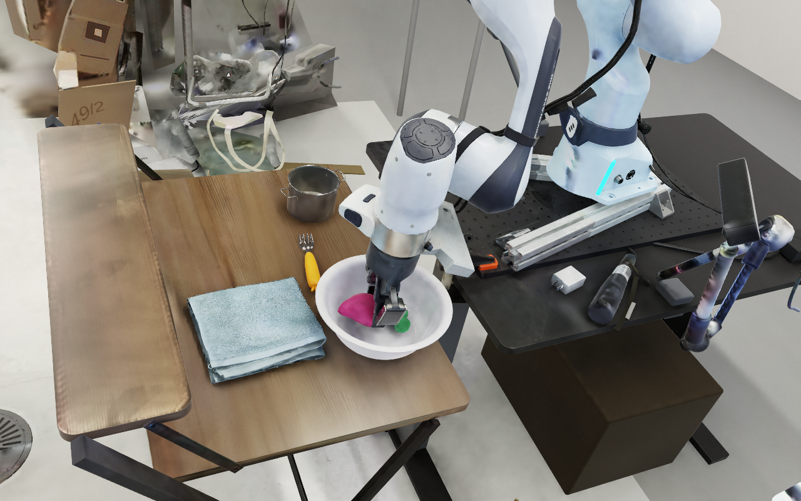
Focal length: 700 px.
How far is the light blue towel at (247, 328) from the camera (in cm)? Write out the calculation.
Real size ≈ 17.2 cm
Edge pixels: (199, 340), (314, 313)
Apparent size = √((314 − 199)² + (340 − 313)²) = 118 px
Depth = focal length × real size ÷ apparent size = 700 × 17.2 ÷ 118 = 102.0 cm
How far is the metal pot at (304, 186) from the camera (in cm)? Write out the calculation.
Real size ≈ 11.3 cm
Edge pixels: (300, 221), (318, 166)
Apparent size = √((318 − 300)² + (221 − 166)²) = 58 px
Depth = focal length × real size ÷ apparent size = 700 × 11.3 ÷ 58 = 136.4 cm
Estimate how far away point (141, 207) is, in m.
1.039
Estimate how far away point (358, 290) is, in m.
1.133
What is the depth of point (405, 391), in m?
1.021
